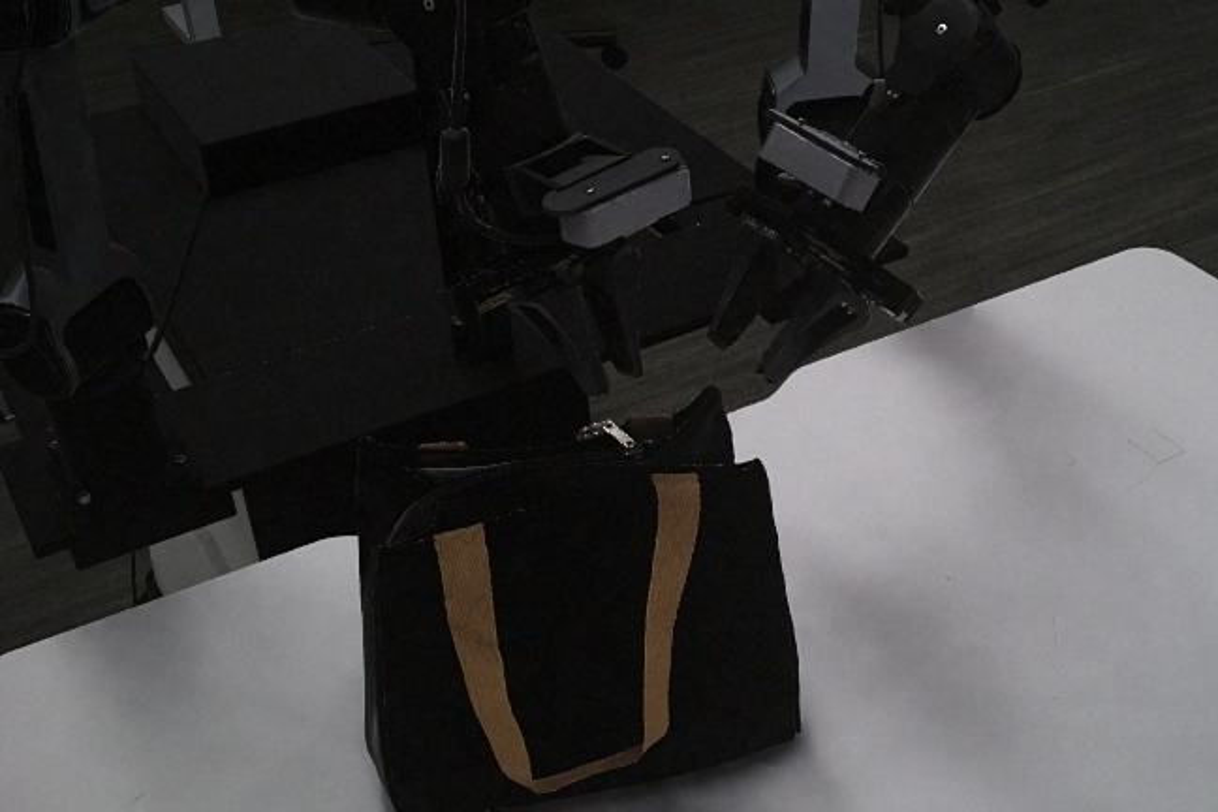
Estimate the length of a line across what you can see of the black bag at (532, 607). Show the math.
Real size: about 23.8 cm
Edge pixels: (362, 633), (783, 571)
Size in the image = sqrt((783 - 362)^2 + (633 - 571)^2) = 426 px
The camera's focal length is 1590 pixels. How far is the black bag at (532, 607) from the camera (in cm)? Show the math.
Distance from the camera = focal length * real size / size in the image = 1590 * 23.8 / 426 = 88.8 cm
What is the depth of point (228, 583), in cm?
111.5
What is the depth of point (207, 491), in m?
1.180
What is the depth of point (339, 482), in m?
1.593
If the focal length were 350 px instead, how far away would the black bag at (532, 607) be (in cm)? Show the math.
Distance from the camera = focal length * real size / size in the image = 350 * 23.8 / 426 = 19.6 cm
